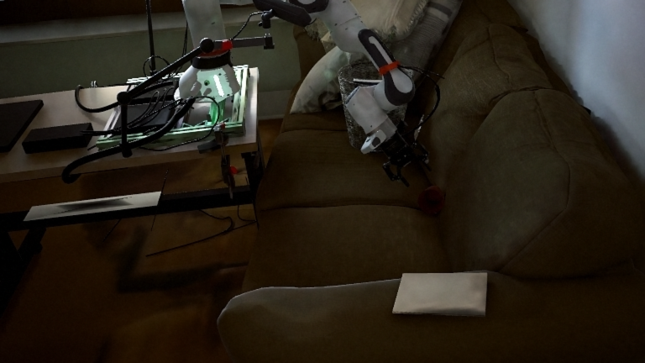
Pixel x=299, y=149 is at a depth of 2.32 m.
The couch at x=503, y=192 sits 1.42 m from the camera.
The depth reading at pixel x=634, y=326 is 1.21 m.
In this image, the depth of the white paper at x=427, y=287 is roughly 1.29 m.
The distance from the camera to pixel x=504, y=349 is 1.25 m.
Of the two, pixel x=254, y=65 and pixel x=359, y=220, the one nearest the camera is pixel x=359, y=220.
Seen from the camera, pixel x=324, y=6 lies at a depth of 1.92 m.
